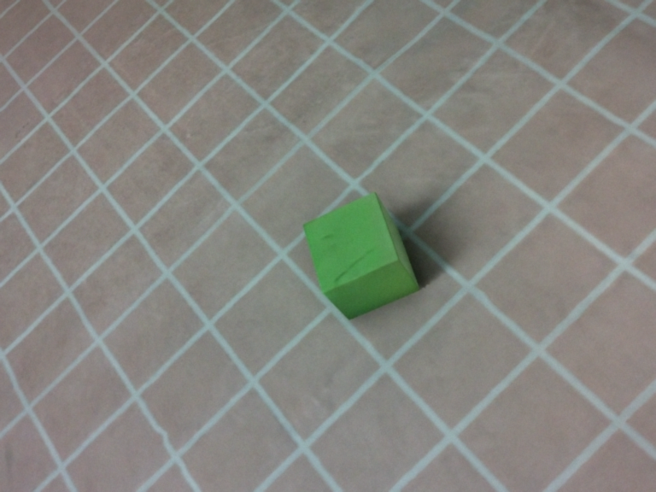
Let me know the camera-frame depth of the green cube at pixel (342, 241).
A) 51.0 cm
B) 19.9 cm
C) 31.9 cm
C
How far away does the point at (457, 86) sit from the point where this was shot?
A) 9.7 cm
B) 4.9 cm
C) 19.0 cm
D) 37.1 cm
D
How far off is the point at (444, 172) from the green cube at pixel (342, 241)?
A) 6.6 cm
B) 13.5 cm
A
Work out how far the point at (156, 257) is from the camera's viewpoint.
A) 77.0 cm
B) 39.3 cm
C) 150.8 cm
B
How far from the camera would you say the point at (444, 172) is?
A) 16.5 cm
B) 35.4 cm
B
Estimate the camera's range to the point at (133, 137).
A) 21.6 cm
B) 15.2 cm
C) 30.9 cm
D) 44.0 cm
D
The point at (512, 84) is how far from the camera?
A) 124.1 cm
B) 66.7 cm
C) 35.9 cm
C
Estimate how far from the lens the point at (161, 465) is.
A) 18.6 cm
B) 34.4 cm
B
